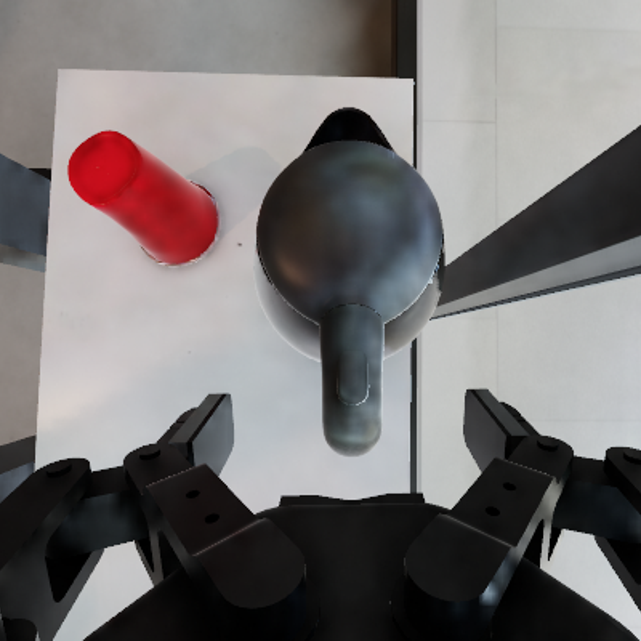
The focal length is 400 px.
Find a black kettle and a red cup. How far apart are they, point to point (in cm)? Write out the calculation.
Black kettle: at (364, 245), depth ≈ 22.4 cm
Red cup: at (161, 202), depth ≈ 35.1 cm
Offset in the image plane ≈ 18.6 cm
Depth offset = 35.1 - 22.4 = 12.7 cm
Distance = √(offset in the image plane² + depth offset²) = √(18.6² + 12.7²) = 22.5 cm
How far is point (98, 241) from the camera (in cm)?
43.8
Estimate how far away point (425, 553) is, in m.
0.059
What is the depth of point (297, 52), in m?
1.211
